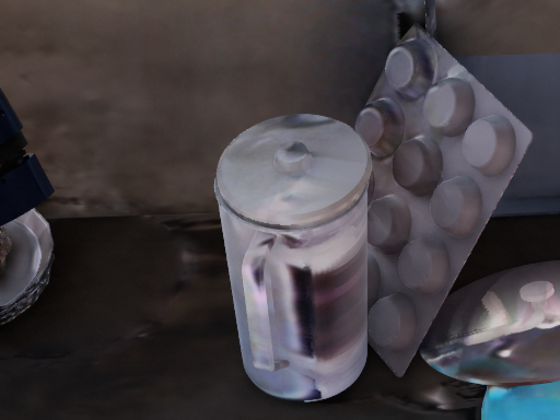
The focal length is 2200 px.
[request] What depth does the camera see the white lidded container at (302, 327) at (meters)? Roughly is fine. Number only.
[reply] 2.3
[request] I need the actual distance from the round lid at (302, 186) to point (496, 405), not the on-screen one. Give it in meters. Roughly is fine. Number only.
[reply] 0.3
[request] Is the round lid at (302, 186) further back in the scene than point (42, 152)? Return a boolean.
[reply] false
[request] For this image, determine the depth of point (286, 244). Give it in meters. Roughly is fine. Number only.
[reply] 2.2
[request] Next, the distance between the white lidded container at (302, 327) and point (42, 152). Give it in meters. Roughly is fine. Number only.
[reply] 0.4
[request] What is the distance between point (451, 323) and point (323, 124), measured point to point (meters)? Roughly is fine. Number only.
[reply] 0.3
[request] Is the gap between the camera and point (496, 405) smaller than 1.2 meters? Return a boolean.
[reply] false
